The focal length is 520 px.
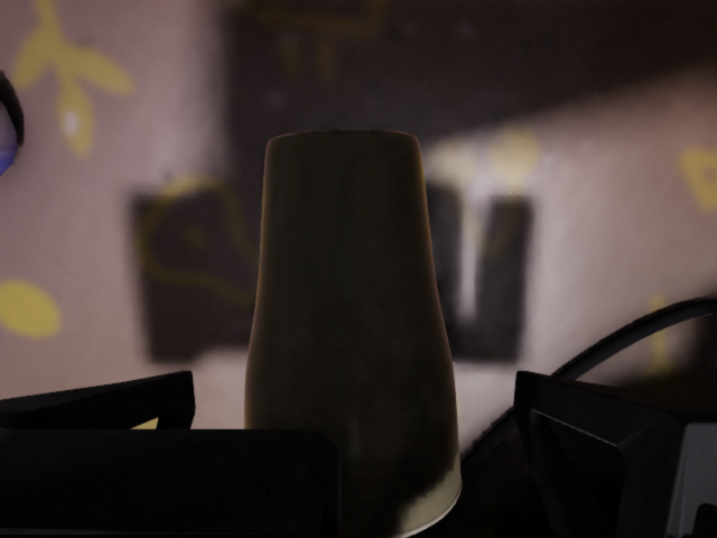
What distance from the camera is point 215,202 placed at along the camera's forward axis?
0.650 feet

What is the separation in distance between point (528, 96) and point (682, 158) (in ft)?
0.210

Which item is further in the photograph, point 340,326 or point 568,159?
point 568,159

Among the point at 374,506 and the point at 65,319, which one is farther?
the point at 65,319

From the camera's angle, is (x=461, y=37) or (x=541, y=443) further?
(x=461, y=37)

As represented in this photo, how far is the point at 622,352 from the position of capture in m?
0.213

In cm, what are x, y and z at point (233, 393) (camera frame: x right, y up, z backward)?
(-5.3, -5.3, -21.8)

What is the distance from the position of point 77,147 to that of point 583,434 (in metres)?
0.235

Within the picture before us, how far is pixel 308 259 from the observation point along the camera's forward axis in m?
0.147

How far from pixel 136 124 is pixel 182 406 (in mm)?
107

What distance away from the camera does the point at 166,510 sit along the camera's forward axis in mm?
66

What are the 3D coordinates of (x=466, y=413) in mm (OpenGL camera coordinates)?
(46, -61, -220)

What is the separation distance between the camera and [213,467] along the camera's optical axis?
7.3cm

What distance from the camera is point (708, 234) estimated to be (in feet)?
0.660

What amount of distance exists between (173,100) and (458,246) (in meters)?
0.120

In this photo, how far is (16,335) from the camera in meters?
0.212

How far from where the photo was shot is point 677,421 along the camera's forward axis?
0.275 feet

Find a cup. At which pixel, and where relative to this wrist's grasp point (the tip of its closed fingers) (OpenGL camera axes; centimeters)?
[381,327], offset (0.8, 2.1, 1.4)
